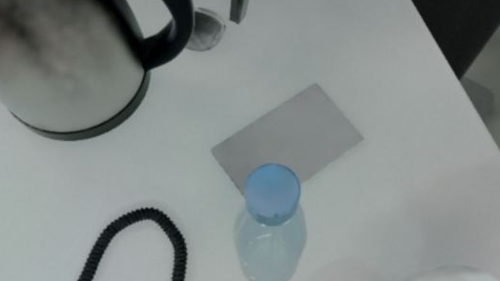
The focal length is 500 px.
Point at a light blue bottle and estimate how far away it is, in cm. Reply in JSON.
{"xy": [279, 245], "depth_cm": 31.5}
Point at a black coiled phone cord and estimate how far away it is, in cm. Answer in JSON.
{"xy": [179, 245], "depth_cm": 47.4}
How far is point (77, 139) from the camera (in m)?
0.518
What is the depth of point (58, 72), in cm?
41.7
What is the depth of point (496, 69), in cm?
147.4
